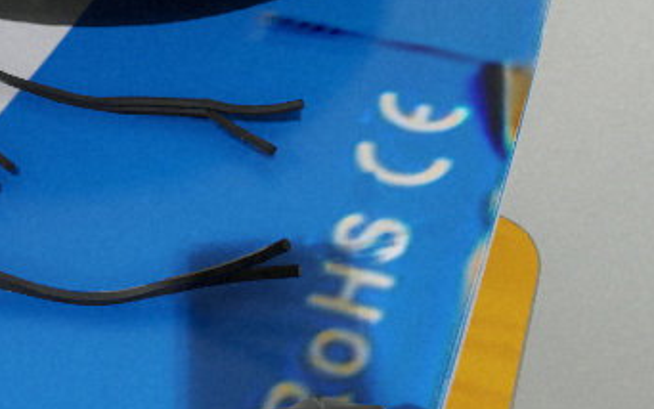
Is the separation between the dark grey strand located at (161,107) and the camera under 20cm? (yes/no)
no
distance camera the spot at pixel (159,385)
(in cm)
23.0cm or so.
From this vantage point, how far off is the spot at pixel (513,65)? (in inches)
12.7in or so.
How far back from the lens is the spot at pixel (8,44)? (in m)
The depth is 0.328m.
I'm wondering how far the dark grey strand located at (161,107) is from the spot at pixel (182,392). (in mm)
Just about 107mm.
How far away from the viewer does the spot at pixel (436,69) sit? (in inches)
That's 12.6in.
